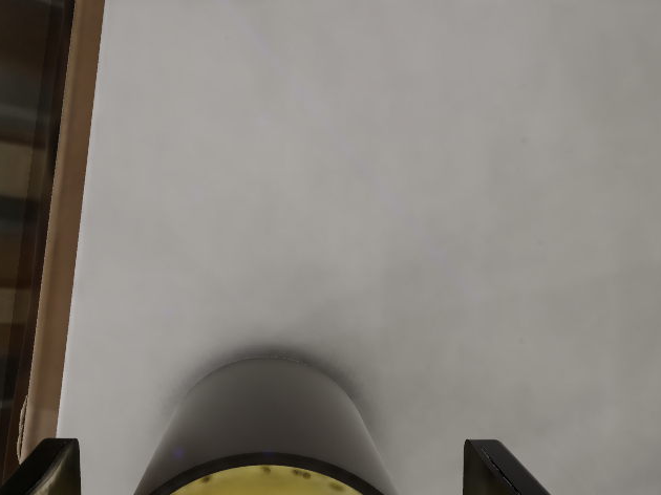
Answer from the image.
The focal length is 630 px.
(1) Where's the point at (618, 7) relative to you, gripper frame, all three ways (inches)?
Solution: Right by 5.3 inches / up by 5.2 inches / forward by 4.1 inches.
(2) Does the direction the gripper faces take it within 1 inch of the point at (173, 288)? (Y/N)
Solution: N.
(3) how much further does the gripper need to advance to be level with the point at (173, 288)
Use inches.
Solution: Roughly 4.1 inches.
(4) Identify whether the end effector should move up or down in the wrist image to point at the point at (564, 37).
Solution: Up.
